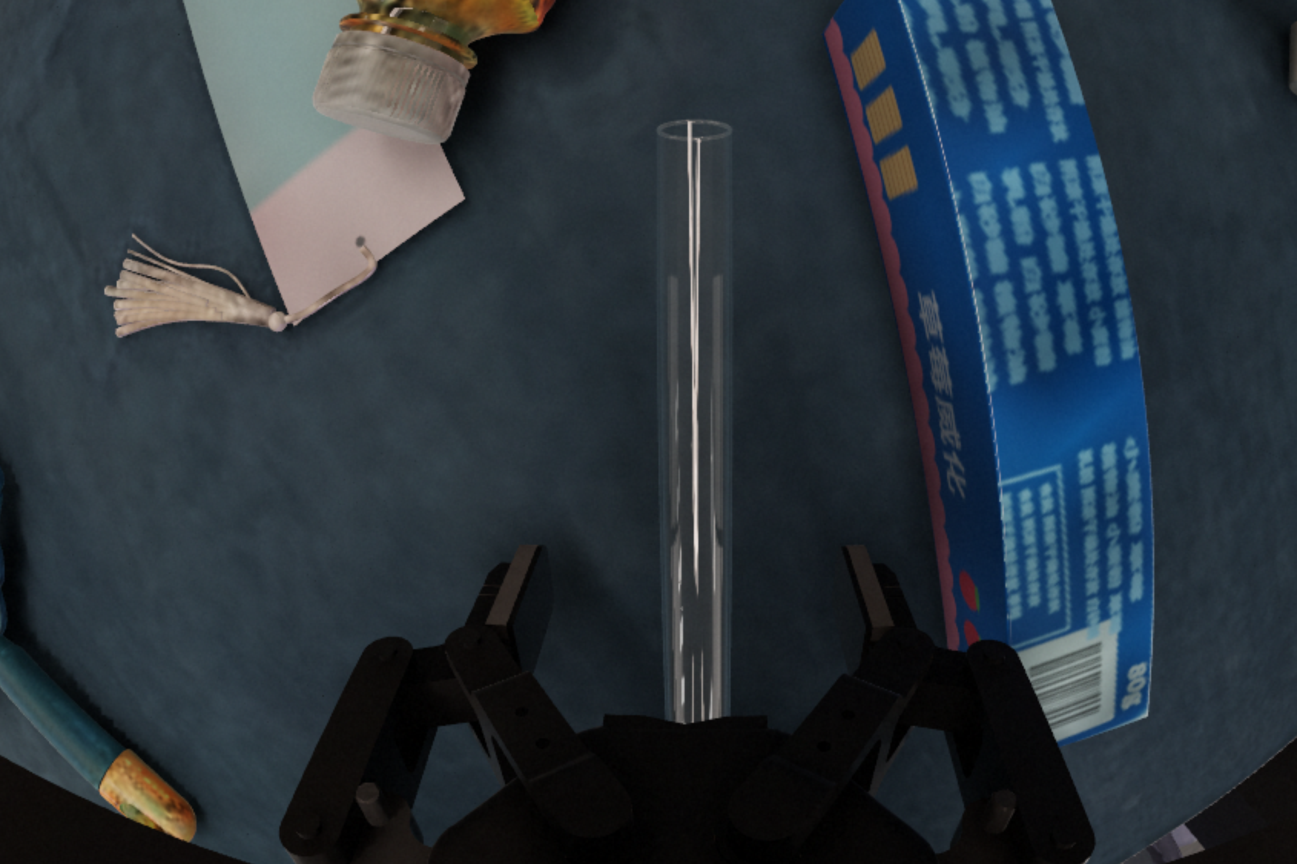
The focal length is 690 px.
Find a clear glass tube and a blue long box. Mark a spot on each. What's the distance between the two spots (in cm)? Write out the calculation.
Clear glass tube: pixel (689, 367), depth ≈ 17.2 cm
Blue long box: pixel (1047, 263), depth ≈ 13.6 cm
Difference across the image ≈ 8.2 cm
Depth difference = 17.2 - 13.6 = 3.6 cm
Distance = sqrt(difference across the image^2 + depth difference^2) = sqrt(8.2^2 + 3.6^2) = 9.0 cm
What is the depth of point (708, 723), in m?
0.121
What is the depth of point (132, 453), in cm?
19.7
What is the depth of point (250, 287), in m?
0.188
